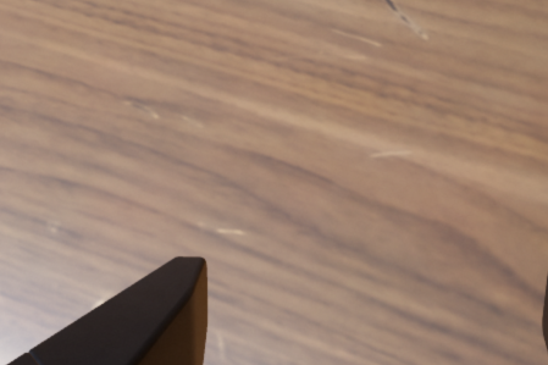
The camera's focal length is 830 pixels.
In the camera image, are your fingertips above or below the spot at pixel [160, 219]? below
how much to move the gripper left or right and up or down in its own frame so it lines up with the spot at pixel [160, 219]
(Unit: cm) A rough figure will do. left: 6; down: 6
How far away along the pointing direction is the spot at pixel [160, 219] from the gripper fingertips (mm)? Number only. 149
